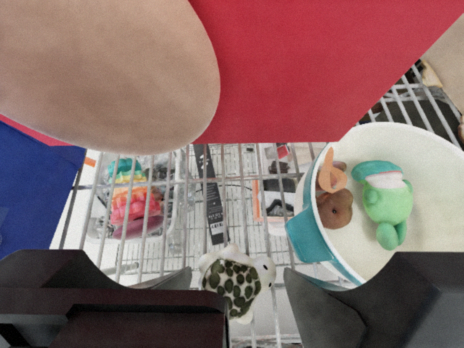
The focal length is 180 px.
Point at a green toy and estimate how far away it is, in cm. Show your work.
Pixel: (380, 195)
Endpoints: (373, 160), (404, 238)
Size in pixels = sqrt((404 - 373)^2 + (238 - 160)^2) = 84 px
Real size: about 6.9 cm
Distance from the camera = focal length * real size / size in pixels = 180 * 6.9 / 84 = 14.8 cm
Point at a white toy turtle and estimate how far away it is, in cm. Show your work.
Pixel: (220, 268)
Endpoints: (198, 261), (257, 297)
Size in pixels = sqrt((257 - 198)^2 + (297 - 261)^2) = 69 px
Real size: about 5.4 cm
Distance from the camera = focal length * real size / size in pixels = 180 * 5.4 / 69 = 14.1 cm
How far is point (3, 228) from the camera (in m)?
0.134
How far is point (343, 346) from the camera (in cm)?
6.9
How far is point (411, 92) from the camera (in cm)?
23.1
